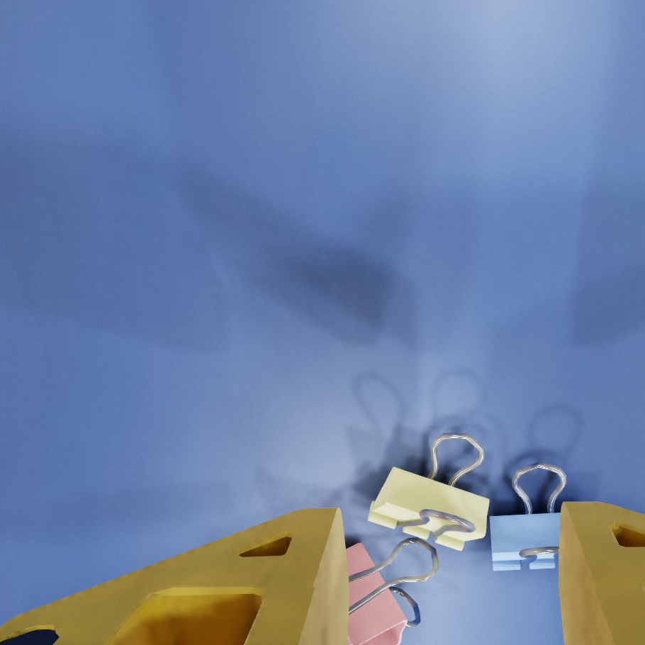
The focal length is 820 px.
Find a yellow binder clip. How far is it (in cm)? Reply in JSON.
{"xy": [425, 511], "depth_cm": 10.4}
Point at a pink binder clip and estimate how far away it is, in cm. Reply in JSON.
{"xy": [383, 618], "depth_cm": 11.3}
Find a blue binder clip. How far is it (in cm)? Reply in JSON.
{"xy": [507, 539], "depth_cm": 11.5}
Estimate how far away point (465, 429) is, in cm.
11.3
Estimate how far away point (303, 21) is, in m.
0.086
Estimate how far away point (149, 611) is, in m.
0.071
